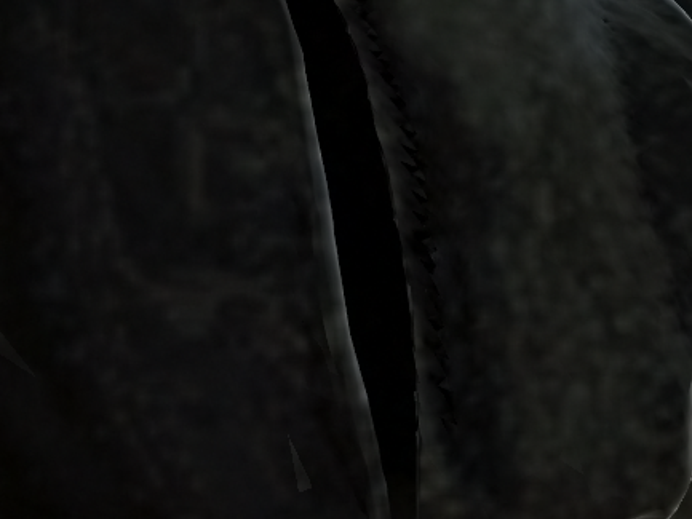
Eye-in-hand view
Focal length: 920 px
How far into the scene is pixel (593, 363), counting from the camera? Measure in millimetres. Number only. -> 117
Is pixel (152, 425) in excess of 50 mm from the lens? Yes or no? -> Yes
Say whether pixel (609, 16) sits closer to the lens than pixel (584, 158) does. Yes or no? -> No
